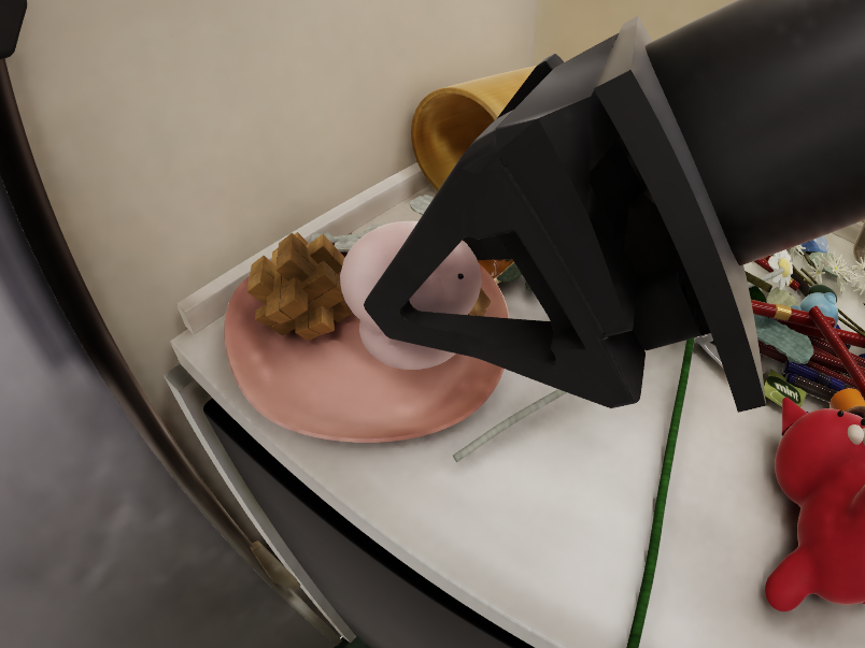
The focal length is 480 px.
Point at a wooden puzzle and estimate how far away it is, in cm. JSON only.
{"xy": [310, 277], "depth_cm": 24.0}
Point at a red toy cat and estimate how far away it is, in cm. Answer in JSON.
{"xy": [851, 550], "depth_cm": 11.0}
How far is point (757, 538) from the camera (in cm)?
15.9
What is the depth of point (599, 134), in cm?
9.4
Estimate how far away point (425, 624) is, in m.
0.25
